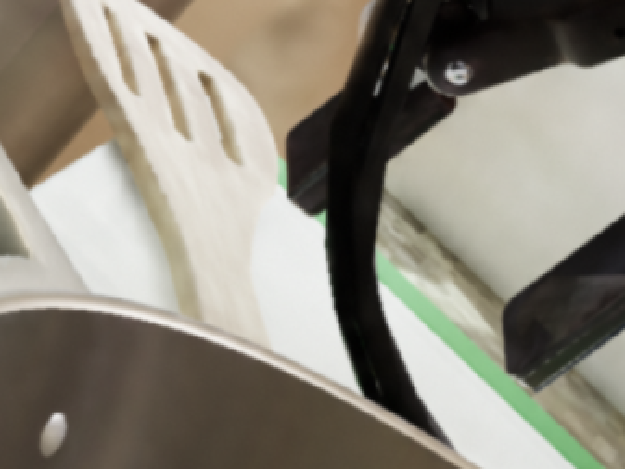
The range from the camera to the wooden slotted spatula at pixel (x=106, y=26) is 35in.
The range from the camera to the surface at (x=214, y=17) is 100in.
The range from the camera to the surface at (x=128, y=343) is 20in.
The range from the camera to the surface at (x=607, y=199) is 39in.
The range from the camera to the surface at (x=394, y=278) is 37in.
